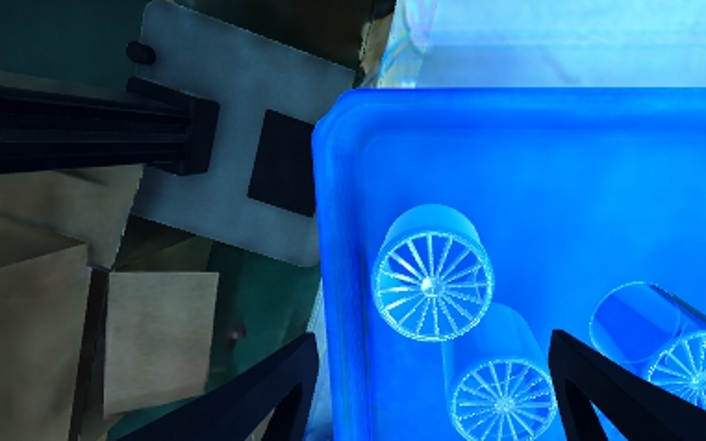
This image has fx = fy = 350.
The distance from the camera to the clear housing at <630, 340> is 14.1 cm.
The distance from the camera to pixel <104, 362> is 88.9 cm.
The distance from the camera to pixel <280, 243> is 88.7 cm.
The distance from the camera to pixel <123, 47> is 110.0 cm.
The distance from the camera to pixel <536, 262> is 18.1 cm.
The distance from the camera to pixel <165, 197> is 92.7 cm.
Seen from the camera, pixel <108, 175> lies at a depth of 76.9 cm.
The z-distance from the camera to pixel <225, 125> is 85.6 cm.
